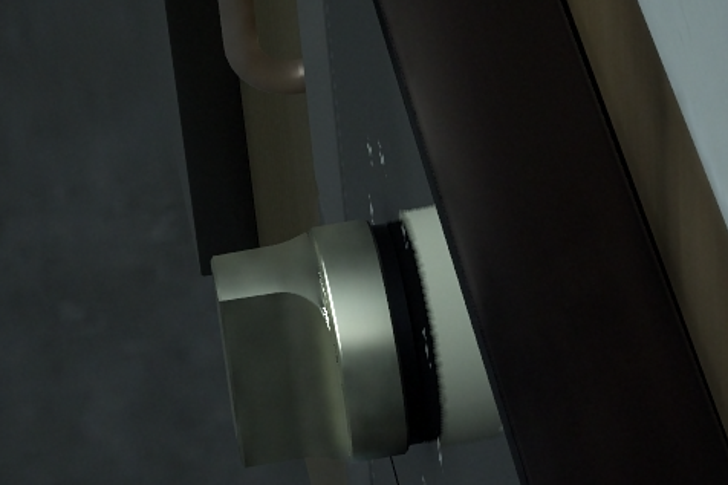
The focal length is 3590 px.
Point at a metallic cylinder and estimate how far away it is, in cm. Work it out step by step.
Position in the image: (312, 314)
Edges: (300, 234), (335, 458)
Apparent size = sqrt((335 - 300)**2 + (458 - 234)**2) = 227 px
True size ~ 3.7 cm
Distance = focal length * true size / apparent size = 3590 * 3.7 / 227 = 58.5 cm
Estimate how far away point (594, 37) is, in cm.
51.8
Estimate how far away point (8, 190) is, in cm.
167.5
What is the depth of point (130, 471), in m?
1.52
